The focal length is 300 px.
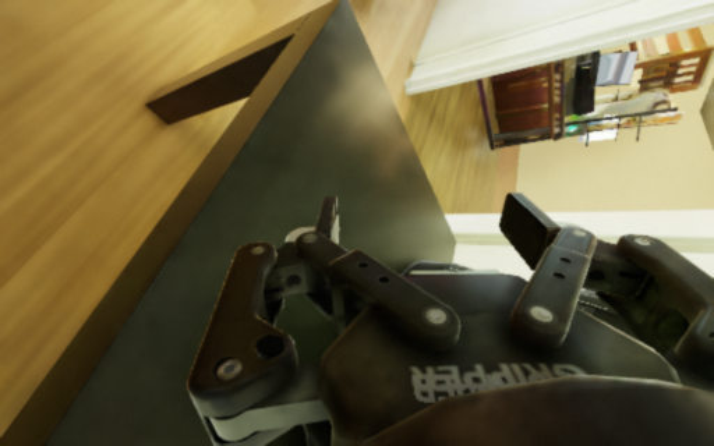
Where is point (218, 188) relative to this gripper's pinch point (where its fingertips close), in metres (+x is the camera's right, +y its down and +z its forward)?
(-0.130, -0.011, 0.040)

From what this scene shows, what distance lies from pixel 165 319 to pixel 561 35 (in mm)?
1619

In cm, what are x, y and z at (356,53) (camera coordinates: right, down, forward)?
(-0.1, -19.9, 35.3)

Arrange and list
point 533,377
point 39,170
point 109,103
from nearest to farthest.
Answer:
point 533,377 < point 39,170 < point 109,103

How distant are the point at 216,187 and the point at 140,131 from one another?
480 mm

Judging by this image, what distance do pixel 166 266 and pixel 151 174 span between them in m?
0.489

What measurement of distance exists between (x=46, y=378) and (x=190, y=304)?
81mm

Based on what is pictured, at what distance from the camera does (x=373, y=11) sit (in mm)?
1252

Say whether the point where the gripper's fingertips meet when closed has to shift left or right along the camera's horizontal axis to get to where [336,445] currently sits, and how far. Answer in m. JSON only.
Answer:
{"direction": "left", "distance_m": 0.037}

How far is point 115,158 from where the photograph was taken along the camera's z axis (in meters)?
0.522

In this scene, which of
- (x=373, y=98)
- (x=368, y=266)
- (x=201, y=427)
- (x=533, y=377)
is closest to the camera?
(x=533, y=377)

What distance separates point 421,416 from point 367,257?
0.178ft

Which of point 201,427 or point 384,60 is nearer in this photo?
point 201,427

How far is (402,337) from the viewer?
76 millimetres

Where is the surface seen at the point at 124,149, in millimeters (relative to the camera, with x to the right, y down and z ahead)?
(-413, -130, 533)

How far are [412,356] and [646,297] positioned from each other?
0.098 meters

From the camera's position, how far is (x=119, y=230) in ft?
1.730

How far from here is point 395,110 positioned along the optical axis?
0.440m

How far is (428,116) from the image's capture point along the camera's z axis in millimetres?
1811

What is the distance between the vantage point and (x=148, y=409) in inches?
6.86

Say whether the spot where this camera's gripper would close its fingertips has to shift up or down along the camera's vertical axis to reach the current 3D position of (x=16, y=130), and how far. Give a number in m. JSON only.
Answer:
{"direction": "up", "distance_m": 0.119}

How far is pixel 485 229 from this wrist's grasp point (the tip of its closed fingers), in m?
0.728

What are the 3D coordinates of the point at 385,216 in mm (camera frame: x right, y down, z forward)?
(40, -9, 417)

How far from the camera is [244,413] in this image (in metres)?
0.067

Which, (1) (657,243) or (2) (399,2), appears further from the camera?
(2) (399,2)

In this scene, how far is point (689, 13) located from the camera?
97.2 centimetres

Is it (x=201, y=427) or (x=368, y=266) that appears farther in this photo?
(x=201, y=427)
